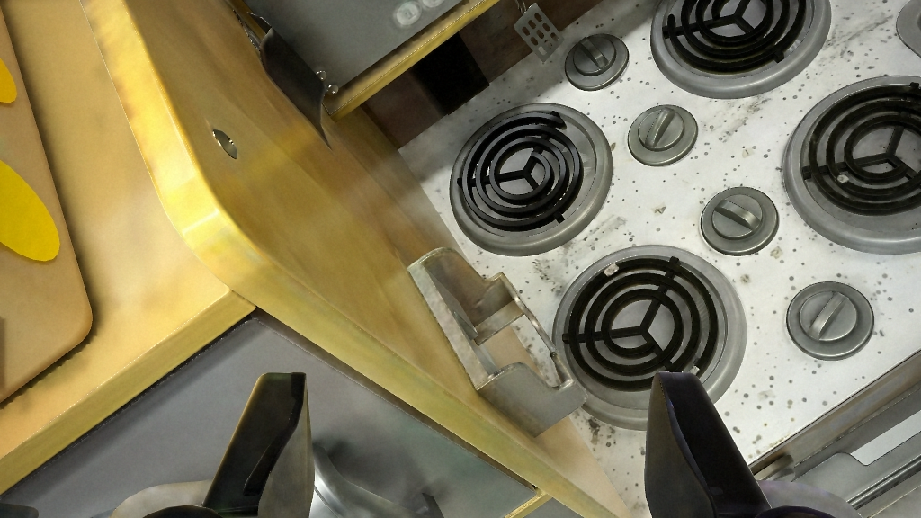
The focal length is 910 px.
Report pixel (443, 422)'s offset above or below the gripper's aim line in the gripper's frame.
Options: up by 9 cm | down by 9 cm
down by 9 cm
Find the gripper displacement, left-right and up-down in the camera view, that aligns it with pixel (252, 229).
Options: left by 5 cm, then up by 0 cm | right by 5 cm, then up by 0 cm
left by 5 cm, then up by 0 cm
What lateral offset do the fingertips have to make up to be aligned with pixel (443, 422)? No need to be exact.
left by 1 cm
Please say whether pixel (361, 28) lies to the right of the robot's hand.
Options: No | Yes
No
vertical distance from gripper axis to pixel (361, 28) (gripper frame)? No need to be exact.
up by 2 cm
Would the gripper still be short of pixel (361, 28) after advancing 21 cm in the direction it points?
Options: No | Yes
Yes
